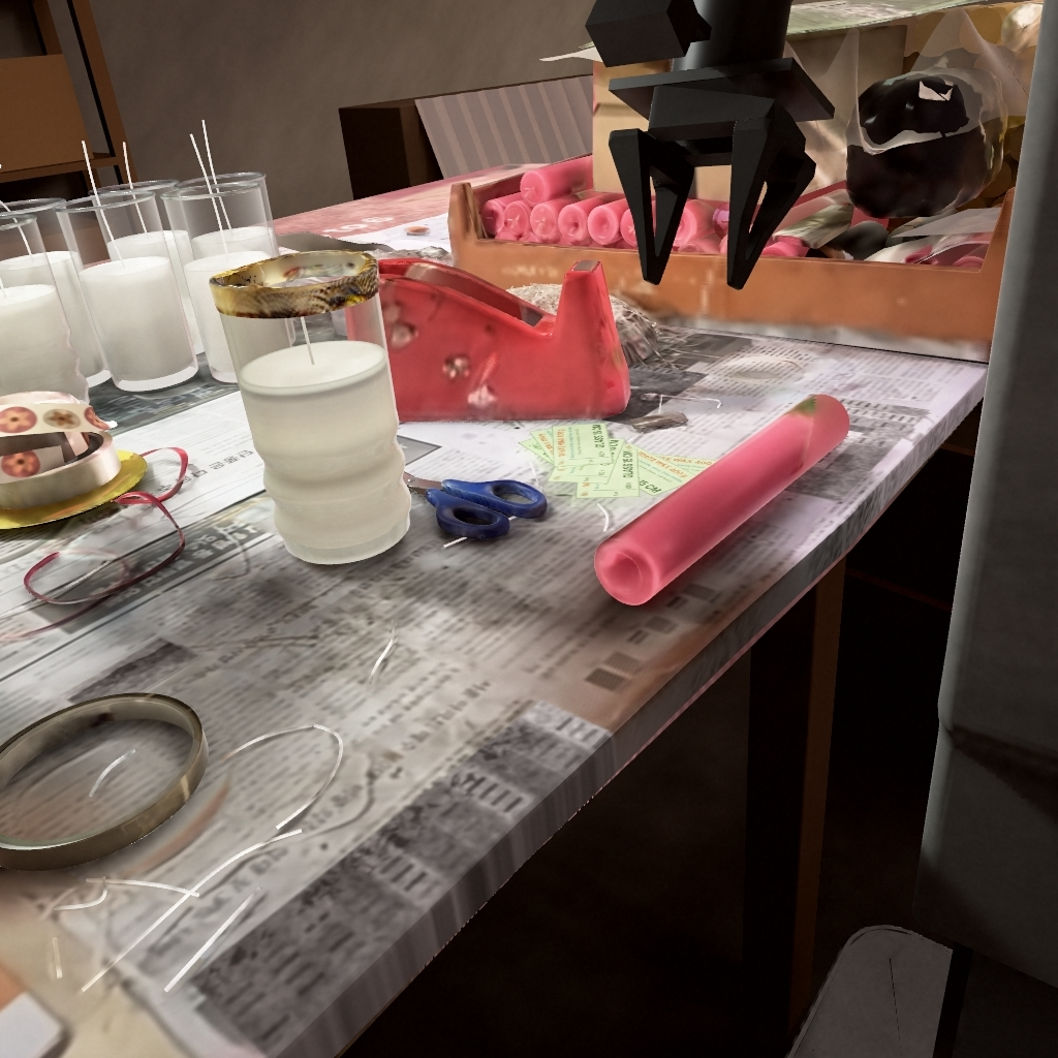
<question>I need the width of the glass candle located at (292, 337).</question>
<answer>3.0 in.</answer>
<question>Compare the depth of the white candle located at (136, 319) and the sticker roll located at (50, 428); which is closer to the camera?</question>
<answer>The sticker roll.</answer>
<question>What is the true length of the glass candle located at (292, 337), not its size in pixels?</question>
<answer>6.6 in.</answer>
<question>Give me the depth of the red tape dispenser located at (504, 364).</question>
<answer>25.4 in.</answer>
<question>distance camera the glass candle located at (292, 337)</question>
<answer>17.1 in.</answer>
